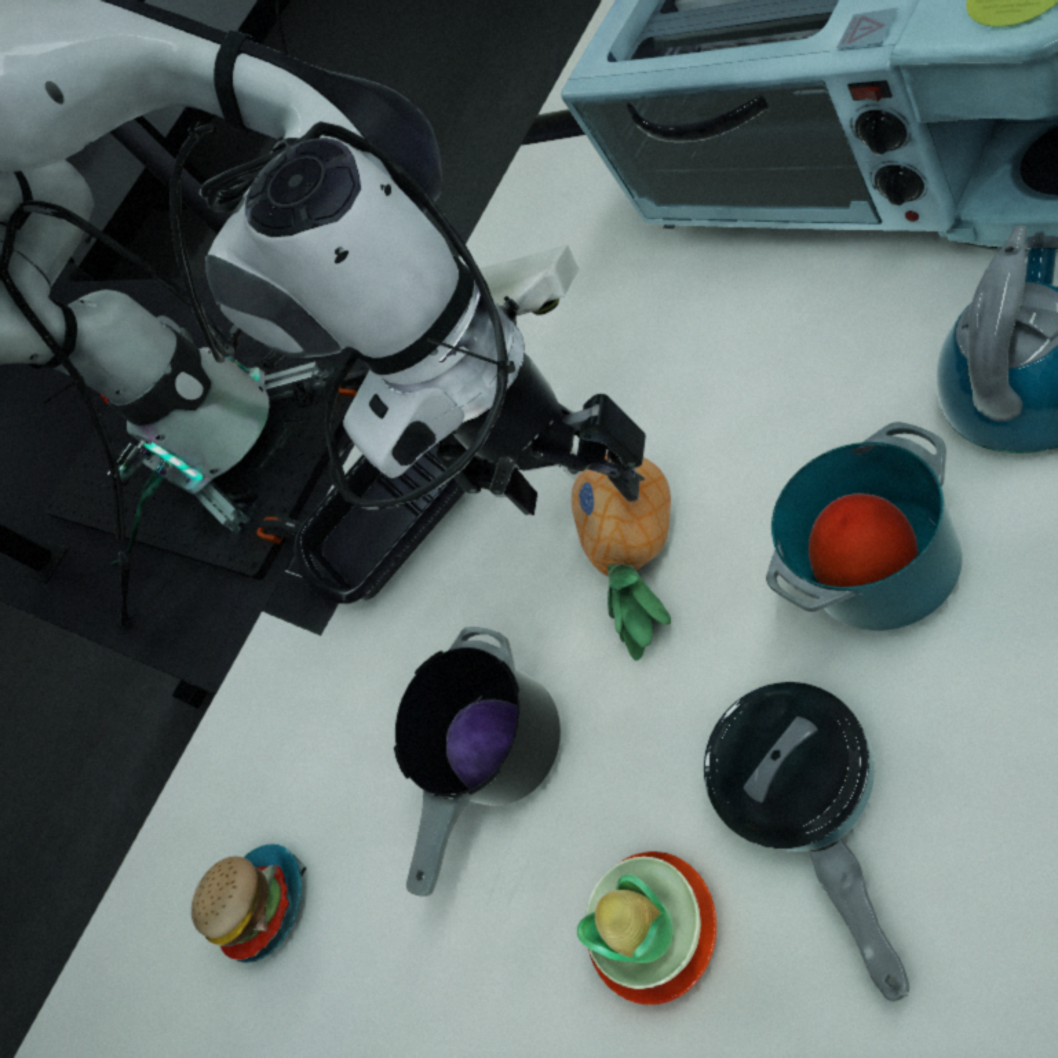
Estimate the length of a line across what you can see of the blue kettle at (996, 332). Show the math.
Real size ≈ 14.1 cm
Edge pixels: (996, 253), (996, 450)
Size in the image = 450 - 253 = 197 px
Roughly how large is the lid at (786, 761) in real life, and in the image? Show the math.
Real size ≈ 11.2 cm
Edge pixels: (786, 682), (786, 848)
Size in the image = 848 - 682 = 166 px
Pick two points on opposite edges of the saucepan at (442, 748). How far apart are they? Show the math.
Real size ≈ 11.0 cm
Edge pixels: (399, 706), (499, 805)
Size in the image = √((499 - 399)² + (805 - 706)²) = 141 px
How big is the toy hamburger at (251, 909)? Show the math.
Real size ≈ 7.8 cm
Edge pixels: (206, 872), (276, 931)
Size in the image = √((276 - 206)² + (931 - 872)²) = 92 px
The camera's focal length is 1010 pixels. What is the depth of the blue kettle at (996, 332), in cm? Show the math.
Depth = focal length · real size / size in the image = 1010 · 14.1 / 197 = 72.3 cm
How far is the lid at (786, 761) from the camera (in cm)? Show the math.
Depth = focal length · real size / size in the image = 1010 · 11.2 / 166 = 68.1 cm
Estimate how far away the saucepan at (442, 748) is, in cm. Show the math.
Depth = focal length · real size / size in the image = 1010 · 11.0 / 141 = 78.8 cm
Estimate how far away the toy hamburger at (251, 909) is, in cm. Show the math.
Depth = focal length · real size / size in the image = 1010 · 7.8 / 92 = 85.6 cm
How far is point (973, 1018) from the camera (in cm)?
57.7
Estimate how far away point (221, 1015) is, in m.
0.859
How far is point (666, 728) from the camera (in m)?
0.769
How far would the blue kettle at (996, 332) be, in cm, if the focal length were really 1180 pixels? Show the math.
Depth = focal length · real size / size in the image = 1180 · 14.1 / 197 = 84.5 cm
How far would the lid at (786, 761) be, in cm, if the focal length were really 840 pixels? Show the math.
Depth = focal length · real size / size in the image = 840 · 11.2 / 166 = 56.7 cm
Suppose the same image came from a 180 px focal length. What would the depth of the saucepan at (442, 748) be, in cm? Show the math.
Depth = focal length · real size / size in the image = 180 · 11.0 / 141 = 14.0 cm
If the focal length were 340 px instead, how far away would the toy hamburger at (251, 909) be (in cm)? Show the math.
Depth = focal length · real size / size in the image = 340 · 7.8 / 92 = 28.8 cm
